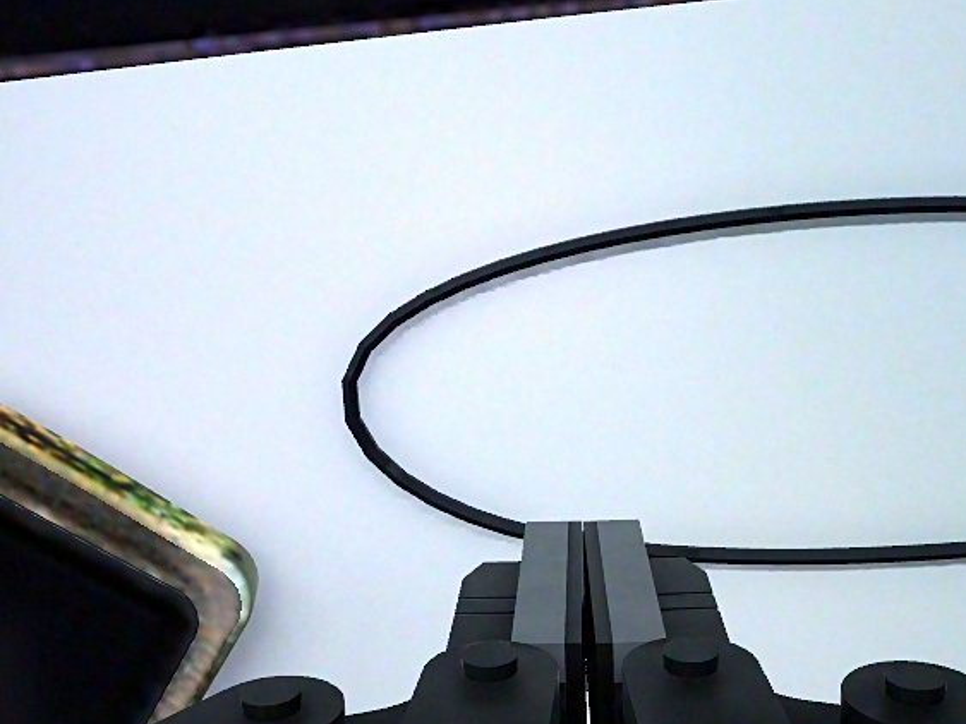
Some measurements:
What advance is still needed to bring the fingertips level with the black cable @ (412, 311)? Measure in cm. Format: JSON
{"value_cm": 10.5}
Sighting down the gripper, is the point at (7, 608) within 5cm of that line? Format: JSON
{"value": false}
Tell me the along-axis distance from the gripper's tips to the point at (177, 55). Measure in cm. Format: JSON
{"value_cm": 10.8}
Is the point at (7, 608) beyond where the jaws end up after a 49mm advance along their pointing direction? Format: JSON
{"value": true}
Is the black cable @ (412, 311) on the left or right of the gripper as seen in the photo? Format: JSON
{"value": "left"}
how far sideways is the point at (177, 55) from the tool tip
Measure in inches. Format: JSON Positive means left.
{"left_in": 2.9}
